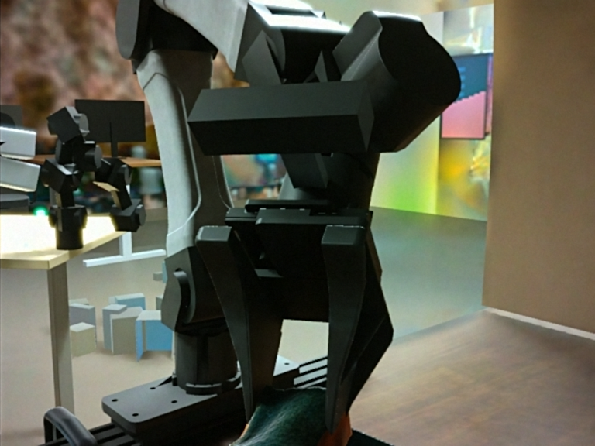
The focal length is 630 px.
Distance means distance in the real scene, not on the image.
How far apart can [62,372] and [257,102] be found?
201.8 centimetres

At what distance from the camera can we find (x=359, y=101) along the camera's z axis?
0.299m

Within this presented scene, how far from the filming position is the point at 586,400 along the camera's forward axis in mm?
694

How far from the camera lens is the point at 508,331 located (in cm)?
92.3

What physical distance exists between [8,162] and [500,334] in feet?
3.679

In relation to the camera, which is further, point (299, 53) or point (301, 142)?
point (299, 53)

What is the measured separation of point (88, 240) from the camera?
1.685 meters

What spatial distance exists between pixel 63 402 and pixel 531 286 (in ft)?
5.570

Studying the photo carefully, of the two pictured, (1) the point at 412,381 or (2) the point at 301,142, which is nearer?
(2) the point at 301,142

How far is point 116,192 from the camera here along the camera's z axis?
1.626 metres

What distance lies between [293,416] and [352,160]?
15.4 cm

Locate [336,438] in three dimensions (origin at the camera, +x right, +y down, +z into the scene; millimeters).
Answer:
(21, 116, 341)

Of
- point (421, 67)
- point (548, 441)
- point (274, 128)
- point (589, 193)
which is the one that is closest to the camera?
point (274, 128)

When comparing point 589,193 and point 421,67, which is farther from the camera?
point 589,193

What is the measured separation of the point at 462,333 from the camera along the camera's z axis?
0.915 metres

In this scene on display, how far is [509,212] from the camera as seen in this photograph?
3.244ft

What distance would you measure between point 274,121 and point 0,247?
147.9 centimetres

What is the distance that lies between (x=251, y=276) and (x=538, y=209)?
70.9cm

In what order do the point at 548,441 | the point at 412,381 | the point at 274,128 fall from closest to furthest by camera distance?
the point at 274,128 < the point at 548,441 < the point at 412,381

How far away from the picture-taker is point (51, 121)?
4.948 ft

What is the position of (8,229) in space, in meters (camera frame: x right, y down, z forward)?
(-0.844, 0.019, 1.851)

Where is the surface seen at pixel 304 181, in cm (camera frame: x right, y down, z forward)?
(0.4, -2.4, 36.7)

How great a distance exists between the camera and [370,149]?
1.316 ft
